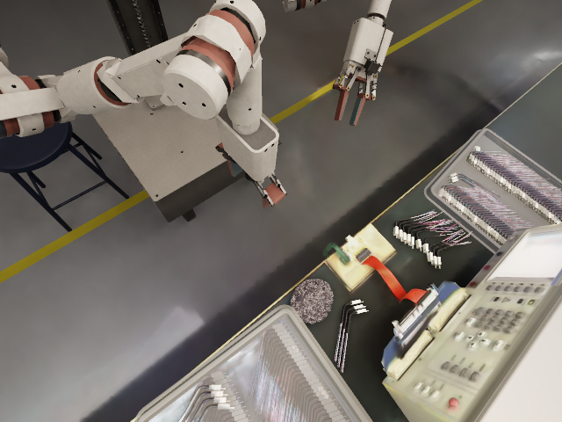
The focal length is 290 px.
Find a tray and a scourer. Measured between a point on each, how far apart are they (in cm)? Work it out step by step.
Tray: at (260, 389), depth ≈ 47.1 cm
Scourer: at (310, 304), depth ≈ 54.4 cm
Difference across the image ≈ 14.3 cm
Depth difference = 54.4 - 47.1 = 7.3 cm
Total distance = √(difference across the image² + depth difference²) = √(14.3² + 7.3²) = 16.1 cm
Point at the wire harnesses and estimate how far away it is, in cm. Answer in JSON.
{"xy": [483, 210], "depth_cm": 70.1}
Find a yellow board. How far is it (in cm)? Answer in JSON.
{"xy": [353, 268], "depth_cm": 60.8}
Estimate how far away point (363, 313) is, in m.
0.584
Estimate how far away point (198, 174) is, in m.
1.067
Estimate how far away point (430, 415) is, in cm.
36.2
